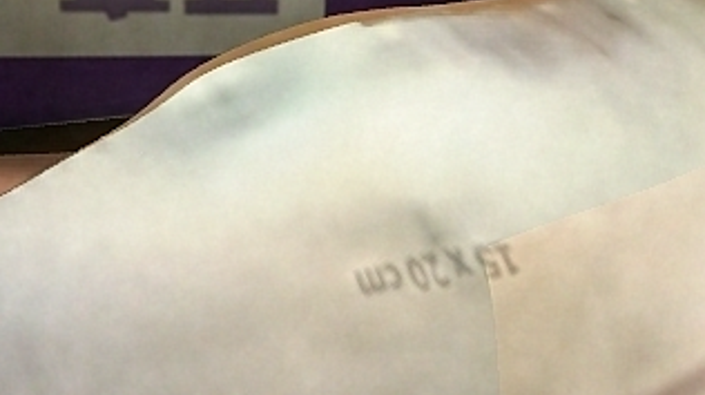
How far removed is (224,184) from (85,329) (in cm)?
1.7

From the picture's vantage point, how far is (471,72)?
157 millimetres

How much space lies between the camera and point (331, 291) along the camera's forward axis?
0.471ft

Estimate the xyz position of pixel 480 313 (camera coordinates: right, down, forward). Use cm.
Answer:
(1.2, 1.1, 15.0)

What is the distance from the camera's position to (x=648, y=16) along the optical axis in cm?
18.4

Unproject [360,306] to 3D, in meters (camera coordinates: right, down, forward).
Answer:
(0.001, 0.010, 0.145)

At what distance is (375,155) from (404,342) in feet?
0.057

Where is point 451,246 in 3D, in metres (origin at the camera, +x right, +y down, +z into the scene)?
(0.009, 0.005, 0.150)

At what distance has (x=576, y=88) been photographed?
6.36 inches

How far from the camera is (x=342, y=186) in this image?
5.75 inches

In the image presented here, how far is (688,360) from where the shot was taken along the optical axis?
172mm

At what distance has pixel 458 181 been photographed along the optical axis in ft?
0.498

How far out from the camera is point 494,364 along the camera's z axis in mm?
152

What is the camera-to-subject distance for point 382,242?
0.147m
